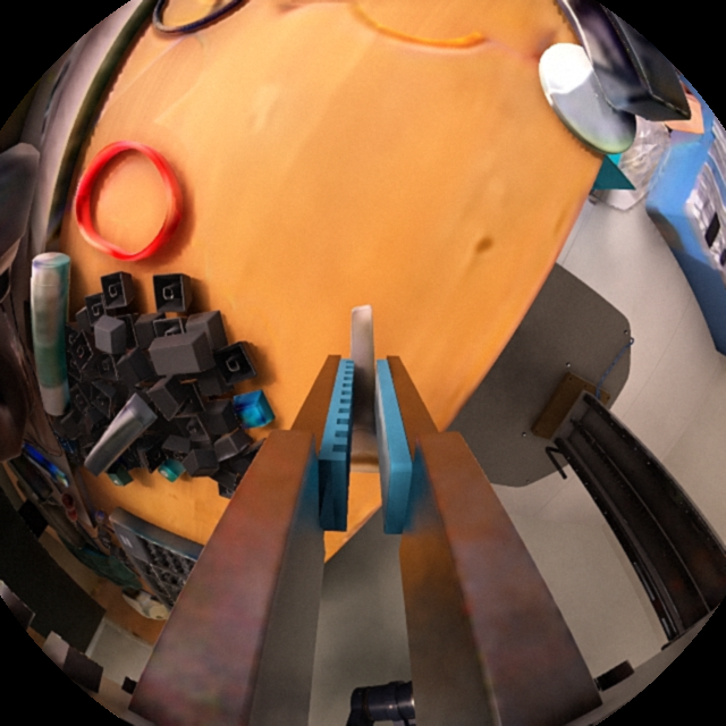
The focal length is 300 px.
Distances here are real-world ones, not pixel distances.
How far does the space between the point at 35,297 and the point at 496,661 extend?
21.7 centimetres

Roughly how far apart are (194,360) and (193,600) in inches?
4.72

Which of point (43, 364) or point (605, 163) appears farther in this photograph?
point (605, 163)

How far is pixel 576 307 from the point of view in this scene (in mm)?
491

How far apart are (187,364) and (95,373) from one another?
0.095m

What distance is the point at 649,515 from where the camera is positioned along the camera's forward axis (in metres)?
0.272

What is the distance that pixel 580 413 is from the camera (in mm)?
535

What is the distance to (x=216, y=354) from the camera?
0.416 feet

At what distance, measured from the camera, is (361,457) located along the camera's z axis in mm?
97

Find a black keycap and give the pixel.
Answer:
(151,456)

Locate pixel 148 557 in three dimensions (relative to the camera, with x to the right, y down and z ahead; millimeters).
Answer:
(-238, 215, 217)

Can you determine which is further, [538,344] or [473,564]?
[538,344]

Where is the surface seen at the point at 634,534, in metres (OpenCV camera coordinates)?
(0.474, 0.300, 0.298)

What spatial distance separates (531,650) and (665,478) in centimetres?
56.1

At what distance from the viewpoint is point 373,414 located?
0.090 metres

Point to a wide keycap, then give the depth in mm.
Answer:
[168, 347], 112 mm

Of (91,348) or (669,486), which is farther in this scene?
(669,486)

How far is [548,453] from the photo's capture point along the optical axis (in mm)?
560

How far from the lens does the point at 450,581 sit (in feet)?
0.060
